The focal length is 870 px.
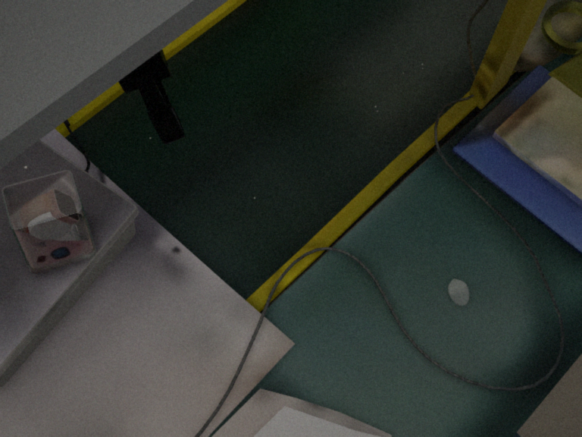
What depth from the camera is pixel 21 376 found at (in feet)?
3.894

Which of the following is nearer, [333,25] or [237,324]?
[237,324]

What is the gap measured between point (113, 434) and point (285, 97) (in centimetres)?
61.1

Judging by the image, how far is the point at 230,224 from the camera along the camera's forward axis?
1.338 meters

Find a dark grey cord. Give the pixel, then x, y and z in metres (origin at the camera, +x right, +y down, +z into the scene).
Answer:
[555,366], at (0.376, 0.211, 1.241)

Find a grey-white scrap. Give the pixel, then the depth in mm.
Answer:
(461, 290), 1286 mm

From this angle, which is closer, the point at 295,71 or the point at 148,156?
the point at 148,156

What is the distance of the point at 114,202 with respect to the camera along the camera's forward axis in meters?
1.210

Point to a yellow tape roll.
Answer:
[571, 48]

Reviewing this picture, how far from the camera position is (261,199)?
136.1 centimetres

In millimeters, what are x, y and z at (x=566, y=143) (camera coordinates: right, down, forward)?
(440, -120, 1390)

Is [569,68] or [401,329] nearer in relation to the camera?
[401,329]

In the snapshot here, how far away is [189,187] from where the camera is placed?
1.362 m

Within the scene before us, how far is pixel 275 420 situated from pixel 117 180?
45.3 cm

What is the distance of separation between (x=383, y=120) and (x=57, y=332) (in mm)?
619

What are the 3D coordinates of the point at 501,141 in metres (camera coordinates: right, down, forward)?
(0.337, -0.123, 1.396)

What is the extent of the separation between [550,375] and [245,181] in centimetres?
54.0

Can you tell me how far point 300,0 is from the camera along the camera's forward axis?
5.062 feet

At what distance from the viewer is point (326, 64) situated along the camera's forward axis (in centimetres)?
148.4

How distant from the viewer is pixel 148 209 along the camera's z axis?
4.397 ft
